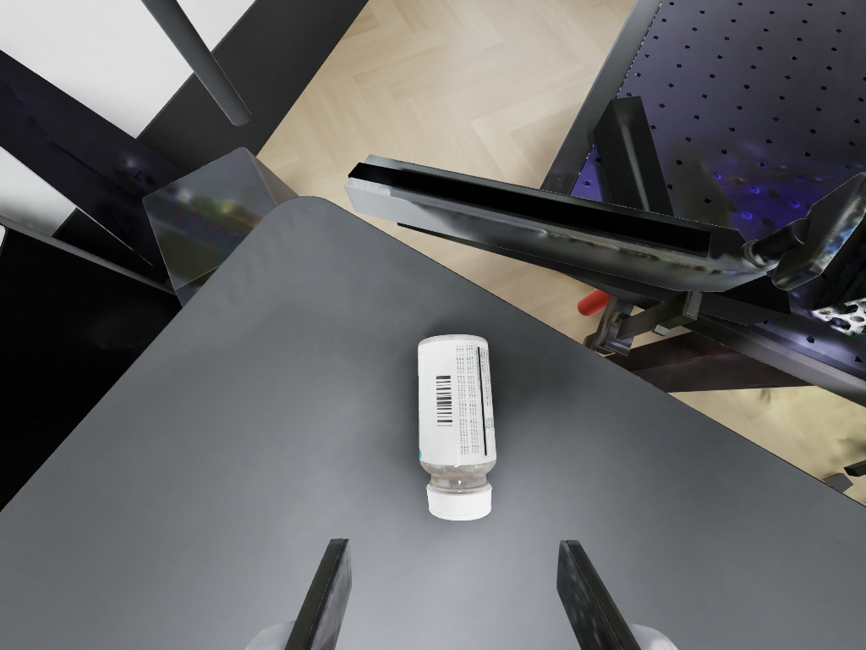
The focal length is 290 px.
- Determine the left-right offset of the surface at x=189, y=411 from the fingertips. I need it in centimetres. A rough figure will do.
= left: 20
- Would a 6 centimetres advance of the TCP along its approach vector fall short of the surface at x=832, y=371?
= yes
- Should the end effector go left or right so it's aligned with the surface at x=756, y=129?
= right
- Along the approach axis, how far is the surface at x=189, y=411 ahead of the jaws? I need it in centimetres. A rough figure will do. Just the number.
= 11
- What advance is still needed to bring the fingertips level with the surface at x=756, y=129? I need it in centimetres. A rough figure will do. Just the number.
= 19
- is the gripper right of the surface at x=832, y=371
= no
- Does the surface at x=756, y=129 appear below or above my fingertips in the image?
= above
